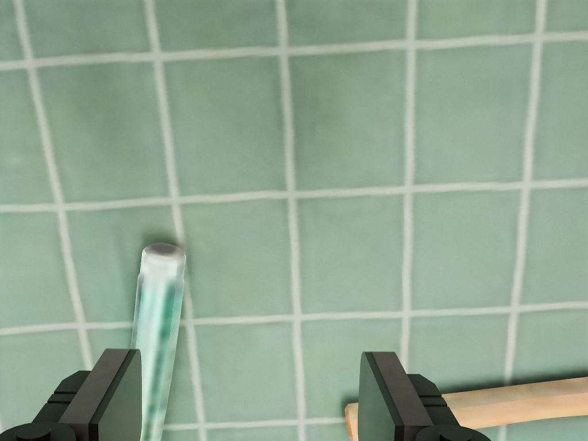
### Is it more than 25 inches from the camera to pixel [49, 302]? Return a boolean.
false

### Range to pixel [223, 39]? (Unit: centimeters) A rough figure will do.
I'd estimate 21 centimeters.

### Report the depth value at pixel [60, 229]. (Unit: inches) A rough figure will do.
Estimated at 9 inches.

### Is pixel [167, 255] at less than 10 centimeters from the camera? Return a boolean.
false

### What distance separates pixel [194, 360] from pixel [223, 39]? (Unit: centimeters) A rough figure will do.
Just about 12 centimeters.

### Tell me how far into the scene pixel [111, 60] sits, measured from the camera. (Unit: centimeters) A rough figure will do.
Estimated at 22 centimeters.

